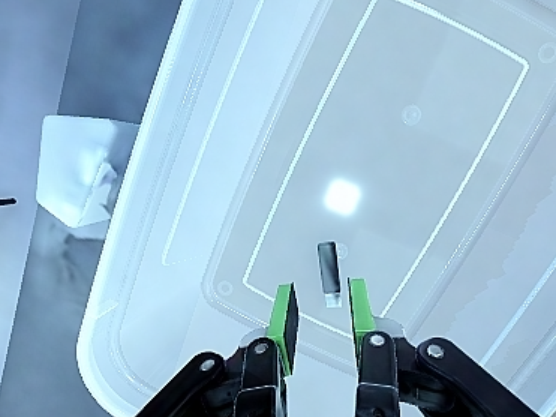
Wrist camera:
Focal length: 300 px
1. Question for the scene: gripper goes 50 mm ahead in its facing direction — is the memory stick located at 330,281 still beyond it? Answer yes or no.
Yes
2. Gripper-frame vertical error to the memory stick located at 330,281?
Down by 36 mm
